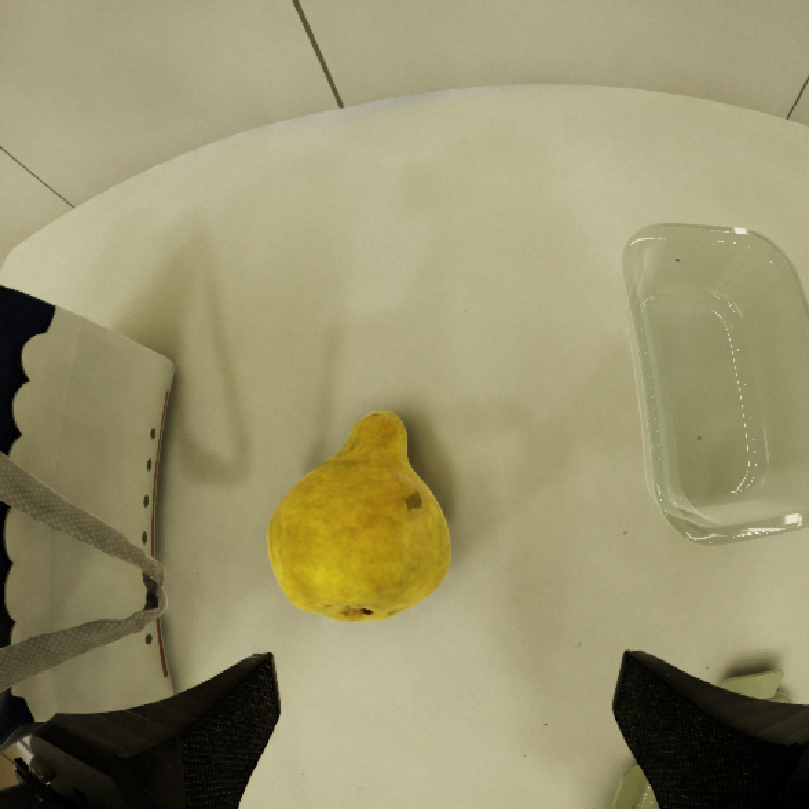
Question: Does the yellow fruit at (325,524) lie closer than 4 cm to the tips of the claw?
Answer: Nope.

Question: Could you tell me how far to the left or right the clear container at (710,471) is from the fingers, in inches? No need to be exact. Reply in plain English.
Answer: For the fingers to line up with the clear container at (710,471), the hand should shift 5 in right.

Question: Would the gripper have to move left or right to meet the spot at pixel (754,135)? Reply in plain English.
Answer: Measured against the claw, the spot at pixel (754,135) lies right.

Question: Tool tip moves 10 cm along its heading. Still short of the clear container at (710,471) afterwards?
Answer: Nope.

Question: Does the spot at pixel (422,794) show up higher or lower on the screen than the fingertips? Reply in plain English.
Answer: In the photo, the spot at pixel (422,794) appears lower than the fingertips.

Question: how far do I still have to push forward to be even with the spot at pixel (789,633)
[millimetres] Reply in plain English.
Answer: The spot at pixel (789,633) lies ahead of the gripper tips, along the gripper axis, by 51 mm.

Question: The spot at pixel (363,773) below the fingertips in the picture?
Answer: Yep.

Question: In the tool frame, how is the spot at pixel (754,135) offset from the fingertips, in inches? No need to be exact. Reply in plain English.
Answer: In the gripper frame, the offset from the fingertips to the spot at pixel (754,135) is 10 in right, 12 in up and 4 in forward.

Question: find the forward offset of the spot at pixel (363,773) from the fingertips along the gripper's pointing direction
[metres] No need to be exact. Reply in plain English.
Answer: The spot at pixel (363,773) lies ahead of the gripper tips, along the gripper axis, by 0.07 m.

